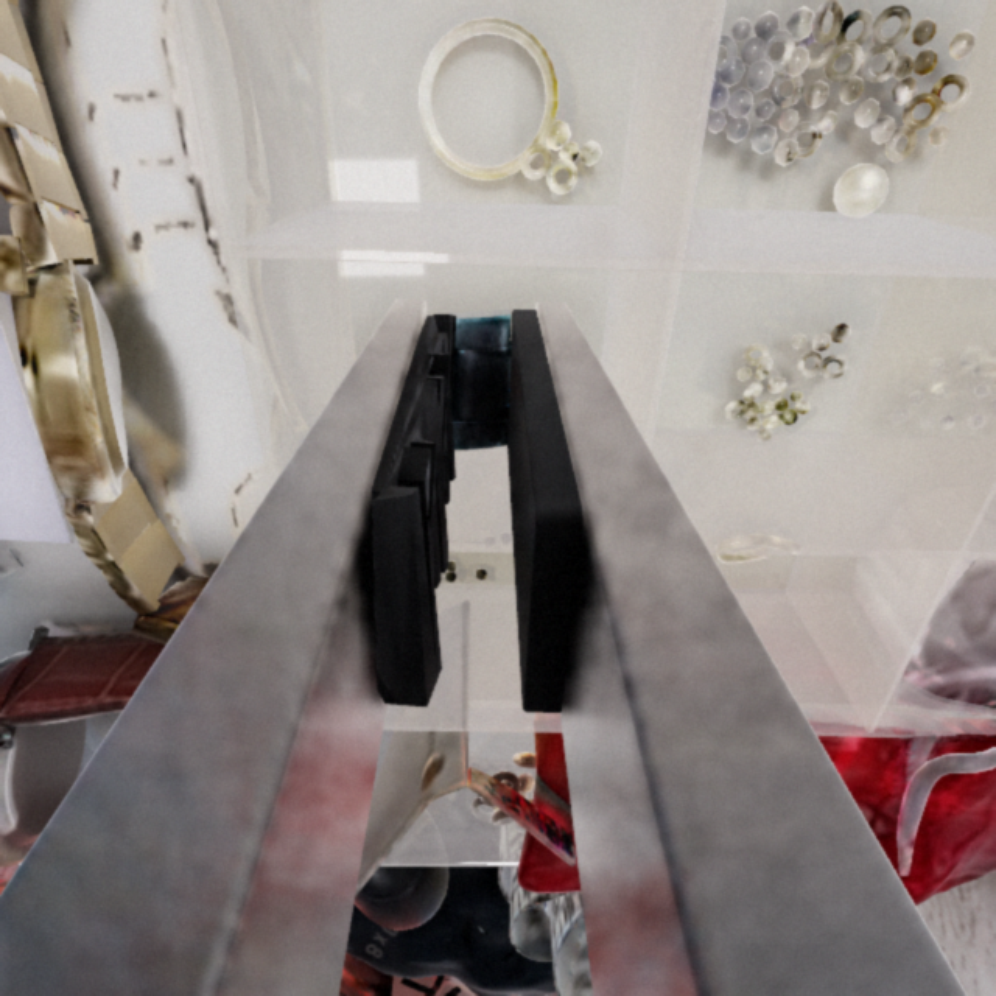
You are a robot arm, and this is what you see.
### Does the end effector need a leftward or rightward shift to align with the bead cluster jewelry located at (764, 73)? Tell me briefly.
Right, no doubt.

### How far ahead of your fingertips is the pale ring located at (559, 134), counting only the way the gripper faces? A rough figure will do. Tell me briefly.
2 centimetres along the approach axis.

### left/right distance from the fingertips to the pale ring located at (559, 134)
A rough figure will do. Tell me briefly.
Estimate: 1 centimetre to the right.

